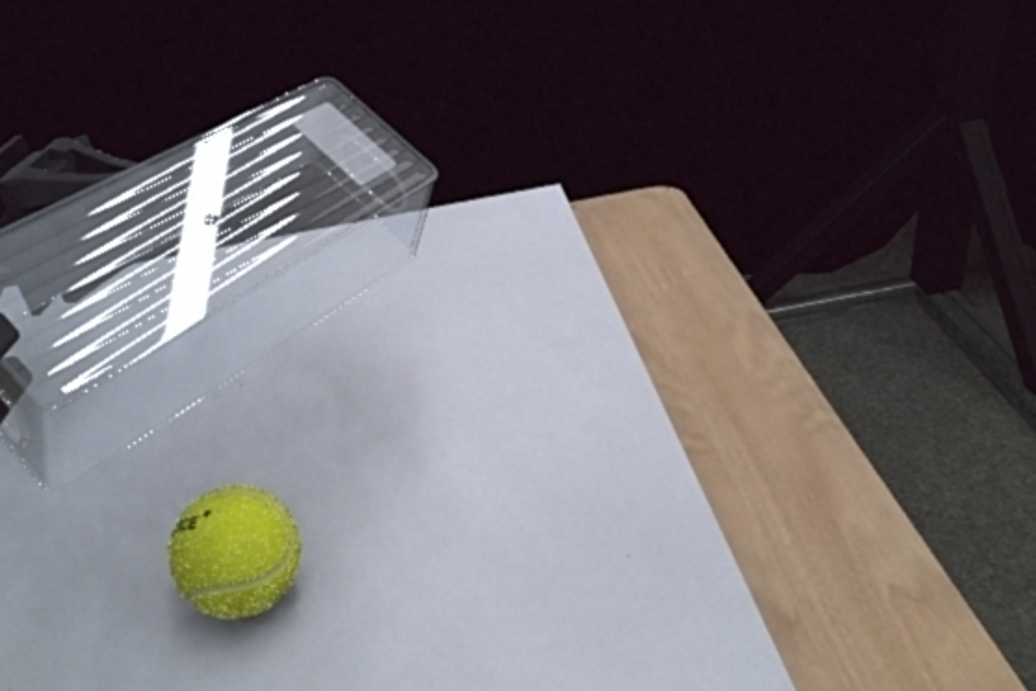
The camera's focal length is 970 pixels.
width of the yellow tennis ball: 0.06m
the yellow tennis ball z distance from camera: 0.47m
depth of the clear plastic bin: 0.43m
